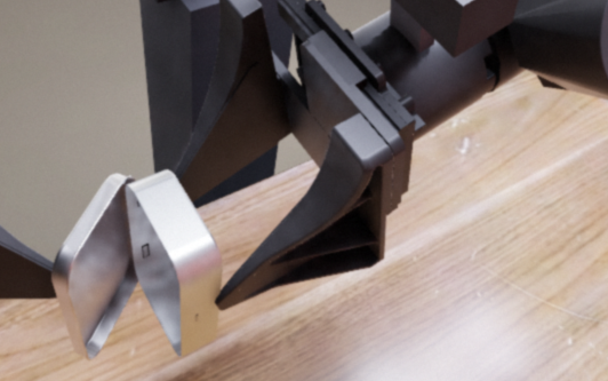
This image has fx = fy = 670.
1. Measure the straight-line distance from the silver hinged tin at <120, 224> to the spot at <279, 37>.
roughly 20.6 inches
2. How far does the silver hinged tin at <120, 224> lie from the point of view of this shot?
roughly 13.0 inches
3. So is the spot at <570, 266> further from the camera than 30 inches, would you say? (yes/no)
no
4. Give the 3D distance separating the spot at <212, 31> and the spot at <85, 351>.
roughly 19.2 inches
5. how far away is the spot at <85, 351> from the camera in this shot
roughly 12.6 inches
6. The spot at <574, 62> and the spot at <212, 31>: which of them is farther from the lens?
the spot at <212, 31>
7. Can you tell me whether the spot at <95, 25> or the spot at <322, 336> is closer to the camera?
the spot at <322, 336>
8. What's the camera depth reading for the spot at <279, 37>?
roughly 31.8 inches
